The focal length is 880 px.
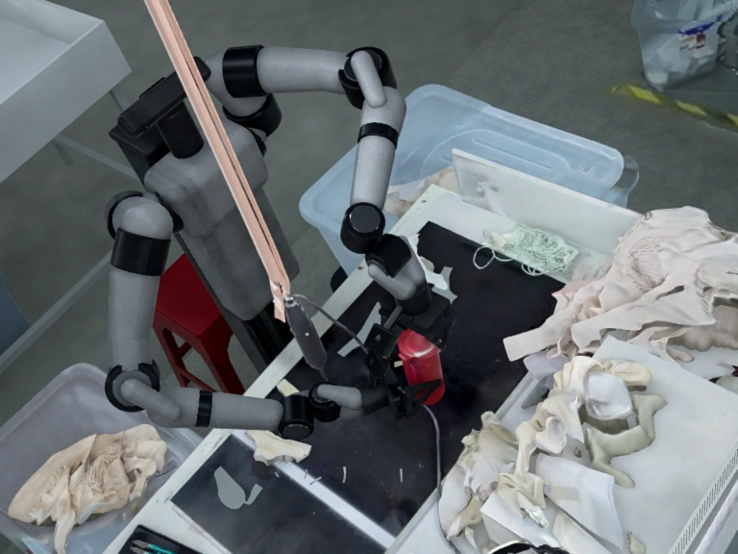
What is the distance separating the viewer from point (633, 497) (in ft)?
4.421

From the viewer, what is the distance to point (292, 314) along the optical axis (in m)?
1.545

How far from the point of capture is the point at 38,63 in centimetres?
281.5

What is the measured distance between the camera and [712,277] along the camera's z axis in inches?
59.37

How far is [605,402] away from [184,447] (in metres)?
0.963

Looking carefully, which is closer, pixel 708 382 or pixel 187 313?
pixel 708 382

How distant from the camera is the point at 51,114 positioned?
2.564 metres

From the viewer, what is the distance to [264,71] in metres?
1.492

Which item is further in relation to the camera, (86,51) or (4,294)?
(4,294)

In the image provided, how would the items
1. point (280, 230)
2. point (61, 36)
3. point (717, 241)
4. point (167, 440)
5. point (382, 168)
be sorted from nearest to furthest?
point (382, 168)
point (717, 241)
point (280, 230)
point (167, 440)
point (61, 36)

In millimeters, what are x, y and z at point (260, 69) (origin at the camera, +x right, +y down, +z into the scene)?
(-183, -350, 1494)

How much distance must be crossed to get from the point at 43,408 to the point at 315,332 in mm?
854

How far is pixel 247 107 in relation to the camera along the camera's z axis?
61.75 inches

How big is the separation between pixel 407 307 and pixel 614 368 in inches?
14.60

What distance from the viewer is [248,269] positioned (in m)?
1.731

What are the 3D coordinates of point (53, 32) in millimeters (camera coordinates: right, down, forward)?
(-1024, -793, 2862)

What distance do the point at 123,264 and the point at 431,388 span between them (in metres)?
0.572
